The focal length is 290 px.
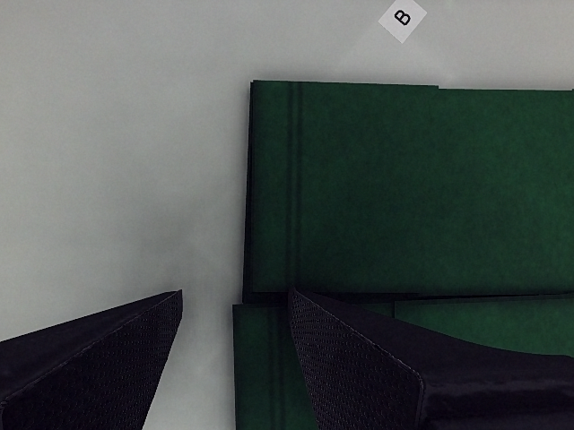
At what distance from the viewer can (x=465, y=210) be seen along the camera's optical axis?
120 mm

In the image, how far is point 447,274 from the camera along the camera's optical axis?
0.120 meters

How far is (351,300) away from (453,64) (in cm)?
11.2

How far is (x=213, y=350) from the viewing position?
12.4 cm

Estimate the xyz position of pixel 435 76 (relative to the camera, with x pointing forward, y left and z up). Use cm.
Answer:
(12.9, -6.5, 6.1)

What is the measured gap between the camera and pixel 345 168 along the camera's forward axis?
0.117 m

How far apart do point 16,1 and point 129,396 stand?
16.0cm

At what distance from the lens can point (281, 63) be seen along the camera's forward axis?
0.412ft

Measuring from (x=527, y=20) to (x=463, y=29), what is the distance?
0.030 meters

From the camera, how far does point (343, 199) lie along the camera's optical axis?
117 millimetres

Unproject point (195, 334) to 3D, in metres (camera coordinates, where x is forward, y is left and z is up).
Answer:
(0.124, 0.039, -0.051)

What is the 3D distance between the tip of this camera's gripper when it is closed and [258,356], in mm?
25

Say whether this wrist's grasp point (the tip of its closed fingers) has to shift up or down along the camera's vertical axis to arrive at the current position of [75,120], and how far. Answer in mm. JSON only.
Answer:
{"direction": "up", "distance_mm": 73}

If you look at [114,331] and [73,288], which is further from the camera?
[73,288]

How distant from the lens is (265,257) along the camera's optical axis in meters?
0.116

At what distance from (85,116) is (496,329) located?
0.188m

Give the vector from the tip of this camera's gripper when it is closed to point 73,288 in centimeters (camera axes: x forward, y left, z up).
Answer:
(0.7, 7.0, 0.3)

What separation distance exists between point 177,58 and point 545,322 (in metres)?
0.185

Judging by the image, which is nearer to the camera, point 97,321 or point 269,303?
point 97,321

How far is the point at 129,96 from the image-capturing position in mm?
122

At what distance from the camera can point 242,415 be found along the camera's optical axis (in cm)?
11.5

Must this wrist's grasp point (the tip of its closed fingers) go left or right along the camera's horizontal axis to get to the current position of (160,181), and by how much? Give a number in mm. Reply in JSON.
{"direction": "left", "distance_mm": 34}

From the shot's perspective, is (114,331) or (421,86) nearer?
(114,331)

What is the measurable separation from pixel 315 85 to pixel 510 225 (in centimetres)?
9.8

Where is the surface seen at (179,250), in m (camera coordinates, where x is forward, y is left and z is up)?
(0.123, 0.045, -0.015)
